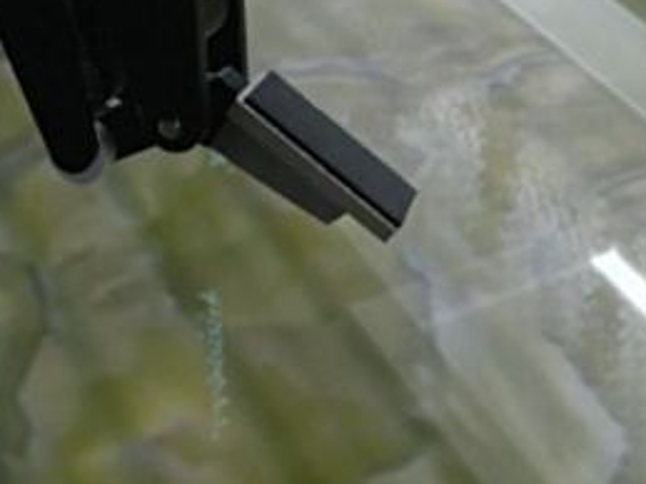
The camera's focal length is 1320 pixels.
Does the surface at <58, 477> appear closer to the camera than the surface at <198, 155> in this picture? (Y/N) -> Y
camera to the surface at <51, 480> distance pls -> approx. 37.9 centimeters
the depth at the surface at <569, 200>? -> approx. 47.8 centimeters
Say which is more distant from the camera: the surface at <357, 450> or the surface at <552, 240>. -> the surface at <552, 240>
